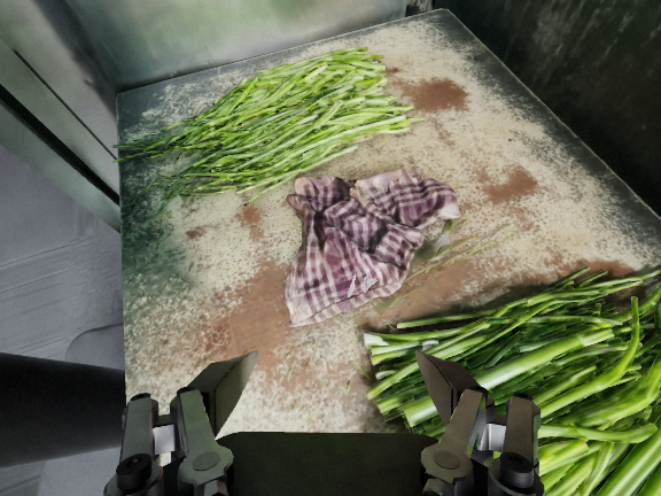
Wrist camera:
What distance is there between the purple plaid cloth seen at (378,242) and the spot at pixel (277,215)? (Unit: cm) I get 13.8 cm.
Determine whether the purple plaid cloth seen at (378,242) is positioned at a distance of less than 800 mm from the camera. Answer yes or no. Yes
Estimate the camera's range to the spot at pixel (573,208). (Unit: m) Roughly 0.373 m.
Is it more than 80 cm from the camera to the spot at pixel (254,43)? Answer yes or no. No
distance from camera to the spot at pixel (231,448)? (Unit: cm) 8.0 cm or so.
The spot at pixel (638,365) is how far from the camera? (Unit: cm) It's roughly 25.2 cm from the lens.
